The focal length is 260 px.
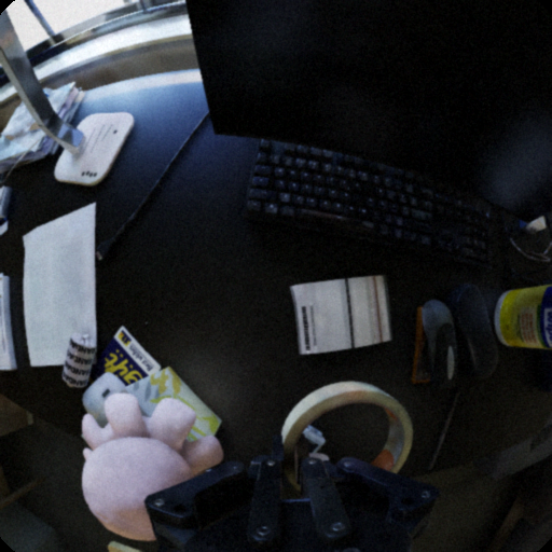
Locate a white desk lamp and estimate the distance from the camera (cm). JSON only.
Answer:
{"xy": [87, 142], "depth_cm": 40.1}

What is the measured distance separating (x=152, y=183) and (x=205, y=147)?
0.364ft

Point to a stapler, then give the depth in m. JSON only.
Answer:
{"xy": [441, 353], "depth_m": 0.288}

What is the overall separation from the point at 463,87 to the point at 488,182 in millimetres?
170

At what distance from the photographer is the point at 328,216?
13.94 inches

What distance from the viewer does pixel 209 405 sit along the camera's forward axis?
13.62 inches

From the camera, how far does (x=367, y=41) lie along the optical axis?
0.145 metres

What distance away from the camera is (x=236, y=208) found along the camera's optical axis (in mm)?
389

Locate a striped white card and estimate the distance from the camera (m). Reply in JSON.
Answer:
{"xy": [327, 314], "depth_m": 0.360}

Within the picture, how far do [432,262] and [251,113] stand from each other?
352 mm

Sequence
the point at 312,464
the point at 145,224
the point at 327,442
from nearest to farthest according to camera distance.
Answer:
the point at 312,464 → the point at 327,442 → the point at 145,224

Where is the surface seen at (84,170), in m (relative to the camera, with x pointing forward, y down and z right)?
(0.391, -0.208, -0.378)

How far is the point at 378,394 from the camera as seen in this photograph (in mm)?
149

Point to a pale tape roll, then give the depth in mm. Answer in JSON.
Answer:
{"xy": [349, 394], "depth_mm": 149}

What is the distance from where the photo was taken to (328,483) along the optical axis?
0.294 ft

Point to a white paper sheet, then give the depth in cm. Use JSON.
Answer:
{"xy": [66, 272], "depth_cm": 37.0}

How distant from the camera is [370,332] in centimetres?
35.8

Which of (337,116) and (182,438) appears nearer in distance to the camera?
(182,438)

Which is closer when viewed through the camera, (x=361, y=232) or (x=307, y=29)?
(x=307, y=29)

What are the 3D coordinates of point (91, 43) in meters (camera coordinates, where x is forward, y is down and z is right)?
(0.427, -0.715, -0.569)

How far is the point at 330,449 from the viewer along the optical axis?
337 millimetres

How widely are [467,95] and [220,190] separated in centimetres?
35.9
